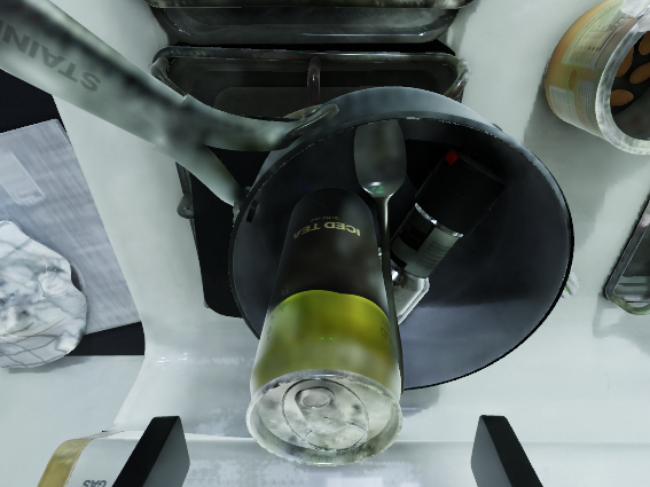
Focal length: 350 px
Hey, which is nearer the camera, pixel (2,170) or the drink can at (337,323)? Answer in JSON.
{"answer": "drink can at (337,323)"}
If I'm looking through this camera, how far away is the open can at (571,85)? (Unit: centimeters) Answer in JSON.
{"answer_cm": 21.2}
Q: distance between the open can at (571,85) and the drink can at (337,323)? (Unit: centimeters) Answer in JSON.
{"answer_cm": 21.4}
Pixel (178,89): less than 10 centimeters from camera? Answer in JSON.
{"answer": false}
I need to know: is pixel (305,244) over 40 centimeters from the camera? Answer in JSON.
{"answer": false}
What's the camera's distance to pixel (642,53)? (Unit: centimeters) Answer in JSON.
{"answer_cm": 22.6}
